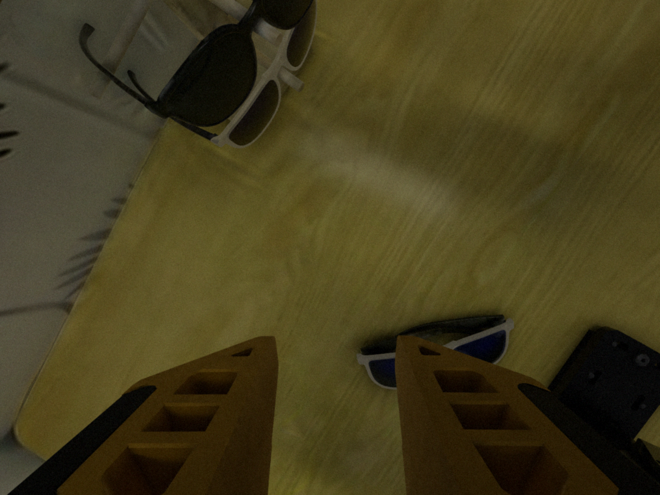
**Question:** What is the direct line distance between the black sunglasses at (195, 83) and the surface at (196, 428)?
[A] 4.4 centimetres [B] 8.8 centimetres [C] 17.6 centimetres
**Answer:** C

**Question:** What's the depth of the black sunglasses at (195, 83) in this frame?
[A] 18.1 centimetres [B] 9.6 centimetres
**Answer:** A

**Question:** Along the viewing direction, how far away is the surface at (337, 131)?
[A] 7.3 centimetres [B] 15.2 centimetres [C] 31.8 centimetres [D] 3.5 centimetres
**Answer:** C

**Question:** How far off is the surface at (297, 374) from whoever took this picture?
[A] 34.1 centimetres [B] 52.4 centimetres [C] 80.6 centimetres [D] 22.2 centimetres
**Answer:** A

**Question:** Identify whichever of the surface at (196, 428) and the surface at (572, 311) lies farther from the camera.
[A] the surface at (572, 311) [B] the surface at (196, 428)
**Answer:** A

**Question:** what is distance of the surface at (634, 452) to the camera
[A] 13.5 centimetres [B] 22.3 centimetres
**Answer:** B

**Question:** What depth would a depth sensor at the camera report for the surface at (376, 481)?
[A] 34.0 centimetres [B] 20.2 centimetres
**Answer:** A

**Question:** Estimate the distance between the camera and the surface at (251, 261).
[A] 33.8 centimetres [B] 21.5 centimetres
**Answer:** A

